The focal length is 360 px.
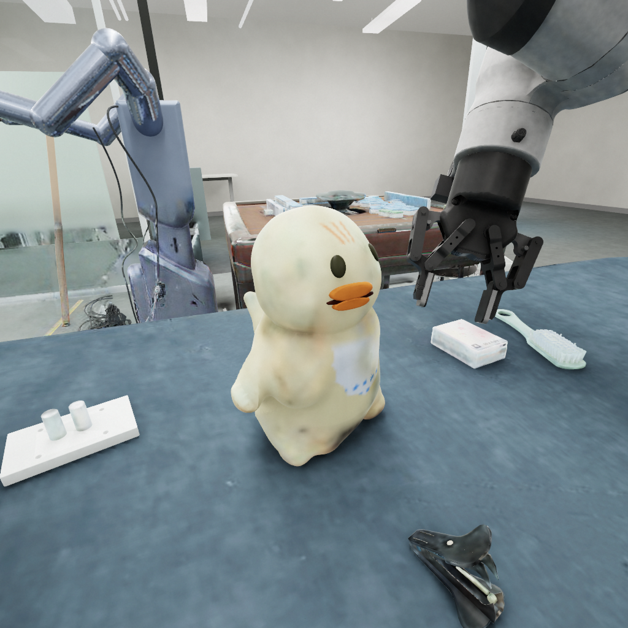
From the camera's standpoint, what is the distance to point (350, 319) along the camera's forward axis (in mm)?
246

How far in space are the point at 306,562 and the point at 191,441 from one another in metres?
0.150

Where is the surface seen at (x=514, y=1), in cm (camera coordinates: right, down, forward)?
(14.7, -22.8, 26.5)

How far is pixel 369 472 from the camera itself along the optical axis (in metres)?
0.287

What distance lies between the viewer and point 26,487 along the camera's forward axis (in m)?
0.284

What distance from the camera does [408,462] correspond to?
0.971ft

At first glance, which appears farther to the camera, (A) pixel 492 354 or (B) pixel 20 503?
(A) pixel 492 354

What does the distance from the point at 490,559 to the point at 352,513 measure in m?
0.093

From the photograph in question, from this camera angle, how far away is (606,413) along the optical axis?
13.50 inches

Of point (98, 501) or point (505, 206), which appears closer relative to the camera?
point (98, 501)

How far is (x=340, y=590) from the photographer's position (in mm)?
210

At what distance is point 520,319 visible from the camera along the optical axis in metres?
0.535

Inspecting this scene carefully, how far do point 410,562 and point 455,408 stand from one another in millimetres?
166

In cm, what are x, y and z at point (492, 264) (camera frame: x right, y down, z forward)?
(19.1, -5.3, 38.8)

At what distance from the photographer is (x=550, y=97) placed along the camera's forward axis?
35.4 centimetres

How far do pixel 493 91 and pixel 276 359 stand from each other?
35.4cm

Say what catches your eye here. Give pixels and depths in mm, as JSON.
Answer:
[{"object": "light green brush", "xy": [570, 354], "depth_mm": 408}, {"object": "small white box", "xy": [466, 345], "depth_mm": 421}, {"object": "yellow plush duck", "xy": [317, 301], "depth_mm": 229}, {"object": "black staple remover", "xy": [446, 554], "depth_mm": 200}, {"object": "white flat board", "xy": [115, 422], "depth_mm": 337}]

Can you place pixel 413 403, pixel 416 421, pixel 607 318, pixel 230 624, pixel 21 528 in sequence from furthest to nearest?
pixel 607 318 > pixel 413 403 > pixel 416 421 > pixel 21 528 > pixel 230 624
